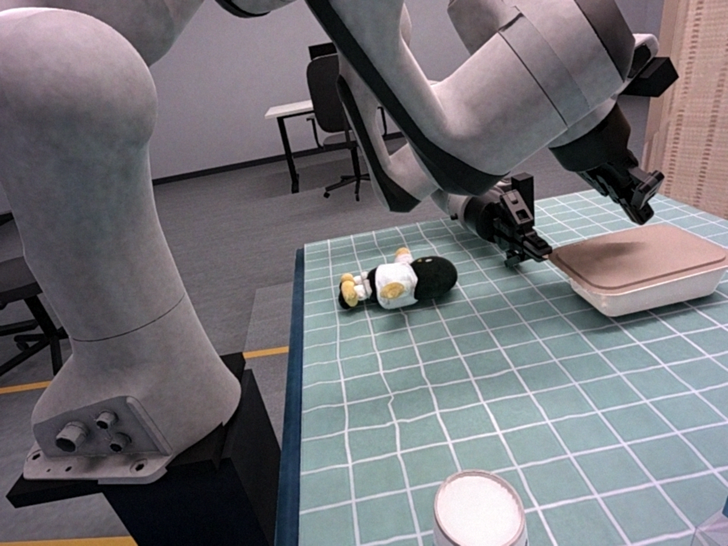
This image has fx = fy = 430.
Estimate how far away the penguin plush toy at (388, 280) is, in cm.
61.9
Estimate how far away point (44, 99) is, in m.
0.255
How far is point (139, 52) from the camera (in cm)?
39.4
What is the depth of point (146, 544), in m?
0.489
